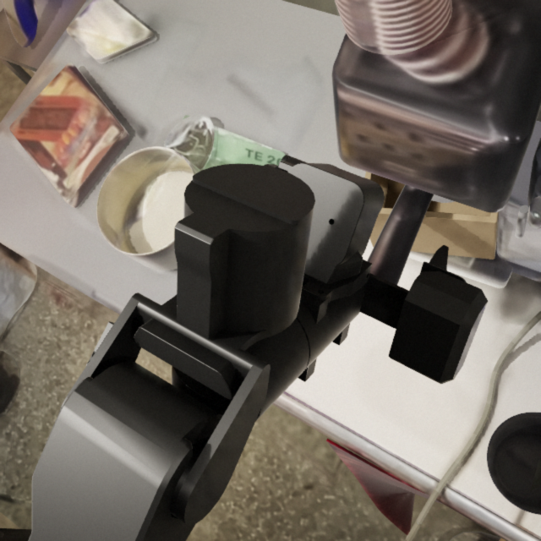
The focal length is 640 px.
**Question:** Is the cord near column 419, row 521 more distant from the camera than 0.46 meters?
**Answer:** Yep.

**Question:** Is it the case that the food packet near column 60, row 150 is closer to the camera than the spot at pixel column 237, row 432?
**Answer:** Nope.

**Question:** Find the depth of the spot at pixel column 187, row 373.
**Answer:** 0.288 meters.

